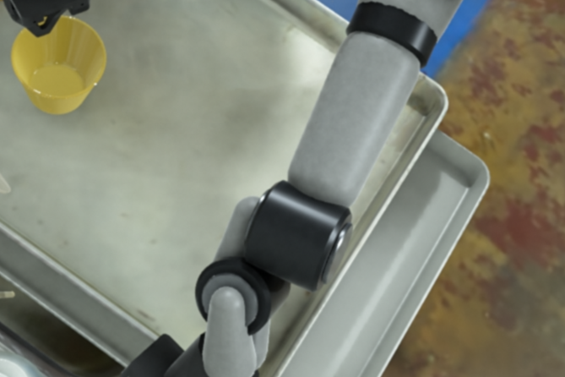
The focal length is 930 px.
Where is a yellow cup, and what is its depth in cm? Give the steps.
Position in the image: (79, 55)
Edge pixels: (21, 84), (101, 39)
Size in the image = √((101 − 21)² + (84 − 39)²) = 92 px
Physical size ≈ 8.9 cm
Depth = focal length × physical size / size in the image = 930 × 8.9 / 92 = 90.0 cm
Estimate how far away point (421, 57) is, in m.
0.662
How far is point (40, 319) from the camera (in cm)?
106.6
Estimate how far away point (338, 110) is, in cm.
64.6
